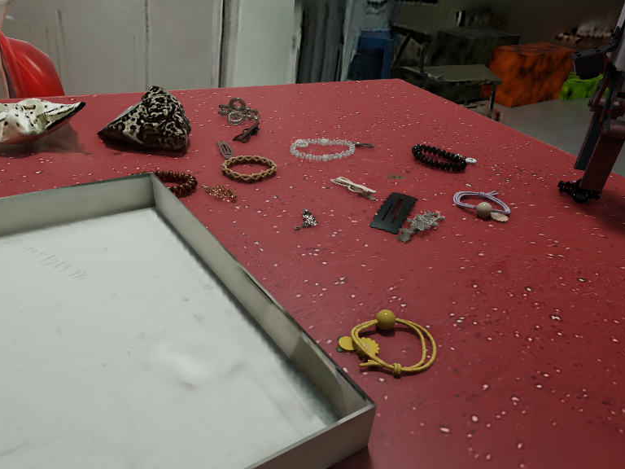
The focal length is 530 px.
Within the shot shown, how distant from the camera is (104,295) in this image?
1.161 feet

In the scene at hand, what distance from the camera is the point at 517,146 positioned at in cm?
72.8

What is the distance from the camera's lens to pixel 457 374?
1.106ft

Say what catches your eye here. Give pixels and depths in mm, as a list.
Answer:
- leopard print scrunchie [161,130]: 563 mm
- black scalloped snap clip [407,203]: 525 mm
- yellow hair tie [386,316]: 358 mm
- black-spotted white scrunchie [13,128]: 513 mm

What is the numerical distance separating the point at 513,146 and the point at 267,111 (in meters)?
0.336

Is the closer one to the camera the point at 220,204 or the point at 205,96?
the point at 220,204

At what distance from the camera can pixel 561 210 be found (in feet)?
1.864

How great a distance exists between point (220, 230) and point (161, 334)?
0.453 feet

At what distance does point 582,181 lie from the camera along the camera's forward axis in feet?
1.850

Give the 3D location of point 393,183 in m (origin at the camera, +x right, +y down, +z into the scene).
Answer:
(0.086, -0.055, 0.578)

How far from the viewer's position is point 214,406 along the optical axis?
11.29 inches

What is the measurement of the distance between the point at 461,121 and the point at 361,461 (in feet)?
2.061

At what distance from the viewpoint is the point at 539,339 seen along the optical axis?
0.379m

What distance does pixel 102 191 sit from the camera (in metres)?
0.436

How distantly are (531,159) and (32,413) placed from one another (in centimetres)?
62.9

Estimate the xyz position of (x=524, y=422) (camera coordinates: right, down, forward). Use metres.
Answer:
(0.120, 0.107, 0.311)

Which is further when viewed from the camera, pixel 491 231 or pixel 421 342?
pixel 491 231

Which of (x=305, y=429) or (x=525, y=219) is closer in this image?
(x=305, y=429)
